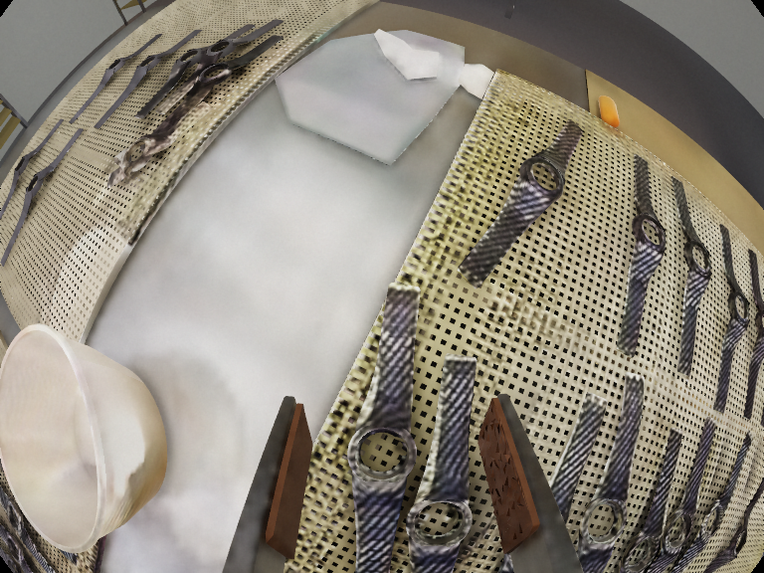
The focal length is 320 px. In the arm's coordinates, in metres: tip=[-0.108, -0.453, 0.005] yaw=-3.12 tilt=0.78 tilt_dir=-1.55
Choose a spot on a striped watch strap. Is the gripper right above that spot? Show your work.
Striped watch strap: at (449, 446)
Going straight down, the gripper lands at: (391, 411)
Error right in the image ≈ 0.033 m
Error up in the image ≈ -0.022 m
Image right, in the arm's axes = (cos(yaw), sin(yaw)) = (cos(-3.12), sin(-3.12)) = (-1.000, -0.022)
Image up, in the arm's axes = (-sin(yaw), cos(yaw)) = (0.022, -1.000)
Move = error right × image right + error up × image up = 0.033 × (-1.000, -0.022) + (-0.022) × (0.022, -1.000) = (-0.033, 0.021) m
Goal = tip + move = (-0.108, -0.453) + (-0.033, 0.021) = (-0.141, -0.432) m
Distance to move = √((-0.033)² + 0.021²) = 0.039 m
Lined up (within 0.02 m)? 0.039 ≥ 0.02, so no
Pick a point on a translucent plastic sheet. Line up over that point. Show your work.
Translucent plastic sheet: at (369, 97)
Going straight down, the gripper lands at: (391, 411)
Error right in the image ≈ -0.017 m
Error up in the image ≈ 0.256 m
Image right, in the arm's axes = (cos(yaw), sin(yaw)) = (cos(-3.12), sin(-3.12)) = (-1.000, -0.022)
Image up, in the arm's axes = (-sin(yaw), cos(yaw)) = (0.022, -1.000)
Move = error right × image right + error up × image up = -0.017 × (-1.000, -0.022) + 0.256 × (0.022, -1.000) = (0.023, -0.256) m
Goal = tip + move = (-0.108, -0.453) + (0.023, -0.256) = (-0.085, -0.709) m
Distance to move = √(0.023² + (-0.256)²) = 0.257 m
Lined up before moving (within 0.02 m)? 0.257 ≥ 0.02, so no
